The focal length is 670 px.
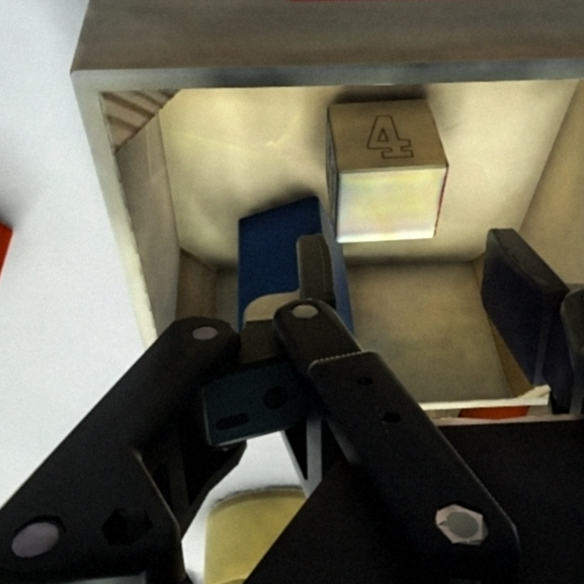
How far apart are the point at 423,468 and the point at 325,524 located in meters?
0.014

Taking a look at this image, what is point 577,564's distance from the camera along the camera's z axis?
0.079m

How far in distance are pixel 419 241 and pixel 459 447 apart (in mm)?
153

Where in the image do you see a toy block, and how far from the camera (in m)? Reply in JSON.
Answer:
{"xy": [369, 140], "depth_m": 0.181}

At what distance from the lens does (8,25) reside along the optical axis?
17.0 centimetres

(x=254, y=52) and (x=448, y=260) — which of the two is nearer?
(x=254, y=52)

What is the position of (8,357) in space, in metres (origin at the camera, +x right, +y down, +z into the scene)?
(-0.126, 0.028, 0.299)

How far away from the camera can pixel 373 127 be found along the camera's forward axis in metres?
0.184

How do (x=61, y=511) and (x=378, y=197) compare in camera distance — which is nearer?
(x=61, y=511)

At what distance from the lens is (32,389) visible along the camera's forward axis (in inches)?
12.65

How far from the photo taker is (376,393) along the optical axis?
0.314 feet

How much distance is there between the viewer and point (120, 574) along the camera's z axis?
77mm

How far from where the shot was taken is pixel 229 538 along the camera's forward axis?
1.376 ft

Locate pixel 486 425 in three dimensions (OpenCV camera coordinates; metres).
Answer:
(0.028, 0.019, 0.102)

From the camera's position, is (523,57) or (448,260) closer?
(523,57)

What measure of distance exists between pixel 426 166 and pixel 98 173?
85mm

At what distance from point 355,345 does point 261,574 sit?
0.045m

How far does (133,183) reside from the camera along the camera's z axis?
0.148 m
